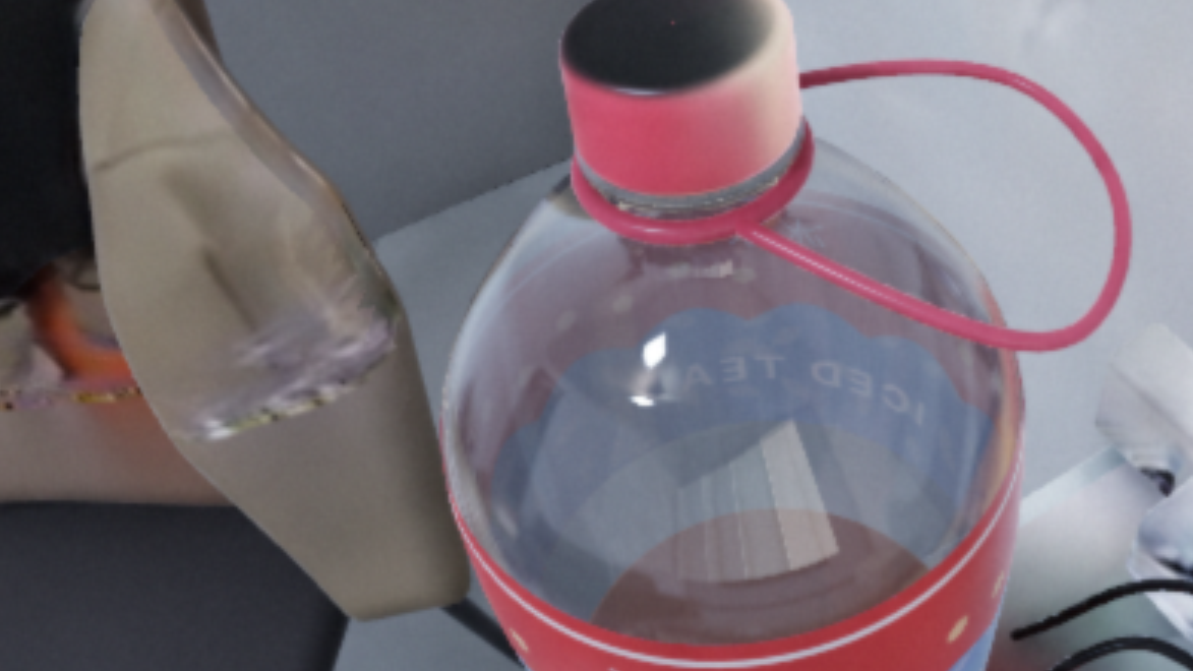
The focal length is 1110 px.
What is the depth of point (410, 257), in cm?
166.8
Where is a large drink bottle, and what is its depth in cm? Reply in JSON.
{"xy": [645, 544], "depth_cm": 15.6}
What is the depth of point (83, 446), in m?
0.73
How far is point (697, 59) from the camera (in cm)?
13.6
